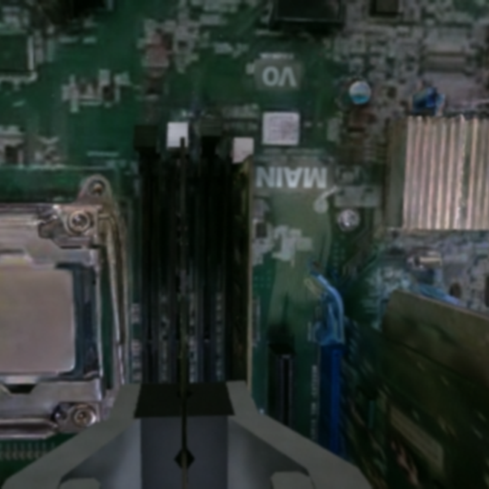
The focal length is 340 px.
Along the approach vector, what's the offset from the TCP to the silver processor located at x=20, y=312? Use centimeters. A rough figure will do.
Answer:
About 4 cm.
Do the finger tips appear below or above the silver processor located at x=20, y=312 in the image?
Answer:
Below.
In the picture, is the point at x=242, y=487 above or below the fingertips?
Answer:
Below.
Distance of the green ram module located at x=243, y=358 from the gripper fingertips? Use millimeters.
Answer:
About 25 mm.
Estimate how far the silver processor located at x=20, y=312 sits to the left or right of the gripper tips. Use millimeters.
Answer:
Left by 56 mm.
